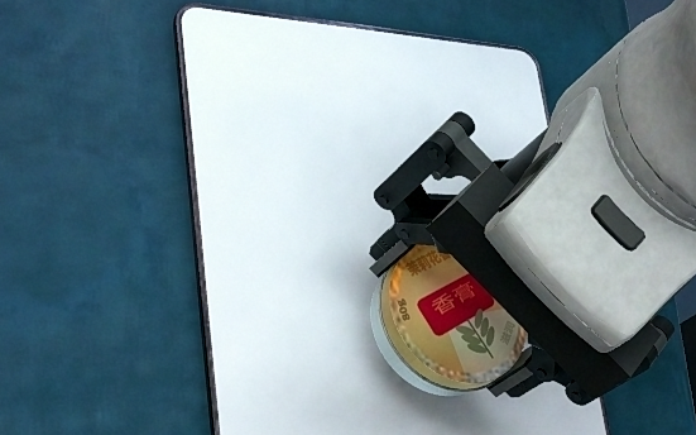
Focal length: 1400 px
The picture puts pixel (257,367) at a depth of 671 millimeters.
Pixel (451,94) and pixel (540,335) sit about 294 millimeters from each other.
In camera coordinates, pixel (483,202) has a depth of 512 millimeters.
